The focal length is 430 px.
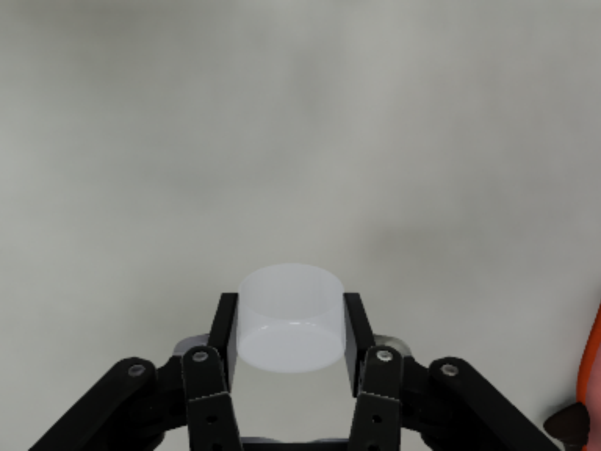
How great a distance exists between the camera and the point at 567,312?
29.8 cm

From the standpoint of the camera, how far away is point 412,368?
0.14 meters

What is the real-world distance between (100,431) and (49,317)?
0.671 feet

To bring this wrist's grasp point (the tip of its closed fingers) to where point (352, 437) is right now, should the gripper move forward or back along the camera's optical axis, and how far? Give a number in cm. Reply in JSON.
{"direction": "back", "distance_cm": 8.1}

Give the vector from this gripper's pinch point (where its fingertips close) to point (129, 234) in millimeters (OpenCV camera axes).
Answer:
(-93, -31, 59)

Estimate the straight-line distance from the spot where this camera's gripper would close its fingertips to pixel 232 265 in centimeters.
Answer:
8.6

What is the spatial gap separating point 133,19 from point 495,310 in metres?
0.27

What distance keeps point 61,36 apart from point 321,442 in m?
0.18

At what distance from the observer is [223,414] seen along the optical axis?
0.347 feet

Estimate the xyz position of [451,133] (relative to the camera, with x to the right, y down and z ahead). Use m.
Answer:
(0.074, -0.045, 0.214)

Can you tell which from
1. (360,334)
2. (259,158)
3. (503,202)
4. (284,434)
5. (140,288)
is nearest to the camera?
(360,334)

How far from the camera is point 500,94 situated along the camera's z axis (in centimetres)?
20.3

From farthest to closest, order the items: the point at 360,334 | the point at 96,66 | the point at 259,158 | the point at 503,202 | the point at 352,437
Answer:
1. the point at 503,202
2. the point at 259,158
3. the point at 96,66
4. the point at 360,334
5. the point at 352,437

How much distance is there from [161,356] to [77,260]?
9.8cm

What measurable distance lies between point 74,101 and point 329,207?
0.14 meters

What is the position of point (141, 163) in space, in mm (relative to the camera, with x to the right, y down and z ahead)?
(-81, -31, 214)

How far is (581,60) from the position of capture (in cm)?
19.6

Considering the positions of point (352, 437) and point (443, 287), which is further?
point (443, 287)

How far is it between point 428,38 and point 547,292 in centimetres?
19.0

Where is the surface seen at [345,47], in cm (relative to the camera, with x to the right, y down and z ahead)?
(1.9, -7.7, 18.7)

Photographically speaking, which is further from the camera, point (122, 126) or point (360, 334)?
point (122, 126)

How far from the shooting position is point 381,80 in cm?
19.6

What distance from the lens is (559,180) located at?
234 mm

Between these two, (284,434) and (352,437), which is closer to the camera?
(352,437)

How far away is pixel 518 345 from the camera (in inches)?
12.48

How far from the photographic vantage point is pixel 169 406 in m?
0.13

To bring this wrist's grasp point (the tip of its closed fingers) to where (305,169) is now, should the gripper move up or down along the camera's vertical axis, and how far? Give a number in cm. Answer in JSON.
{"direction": "up", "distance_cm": 6.5}
